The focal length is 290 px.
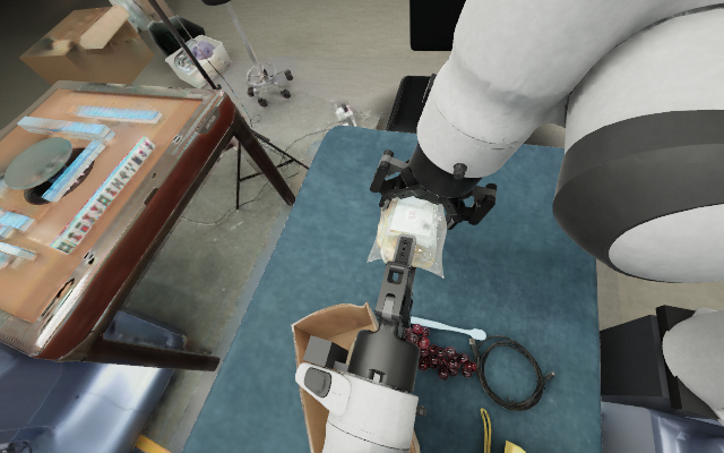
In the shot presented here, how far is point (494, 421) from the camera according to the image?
514mm

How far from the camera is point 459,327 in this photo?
1.956 ft

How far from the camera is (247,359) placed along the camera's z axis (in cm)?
63.3

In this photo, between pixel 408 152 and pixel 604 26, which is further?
pixel 408 152

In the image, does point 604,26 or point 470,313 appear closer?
point 604,26

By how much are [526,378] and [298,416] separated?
1.422 ft

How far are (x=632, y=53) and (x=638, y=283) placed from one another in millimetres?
1567

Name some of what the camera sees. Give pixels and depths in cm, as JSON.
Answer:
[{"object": "grapes", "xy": [453, 368], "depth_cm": 53.4}, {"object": "cable", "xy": [522, 407], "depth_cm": 51.1}]

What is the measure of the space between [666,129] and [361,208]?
0.666 meters

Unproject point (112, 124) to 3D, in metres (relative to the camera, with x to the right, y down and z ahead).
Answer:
(-0.980, -0.402, 1.156)

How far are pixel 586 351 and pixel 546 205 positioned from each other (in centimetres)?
31.9

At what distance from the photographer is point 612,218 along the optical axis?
0.134 m

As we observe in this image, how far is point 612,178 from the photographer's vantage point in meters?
0.130

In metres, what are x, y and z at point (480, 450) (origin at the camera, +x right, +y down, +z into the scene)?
(0.201, 0.379, 0.499)

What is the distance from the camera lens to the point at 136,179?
976 millimetres

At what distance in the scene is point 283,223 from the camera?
5.622ft

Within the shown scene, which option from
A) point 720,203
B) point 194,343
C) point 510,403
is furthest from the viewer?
point 194,343

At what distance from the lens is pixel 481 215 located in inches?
13.94
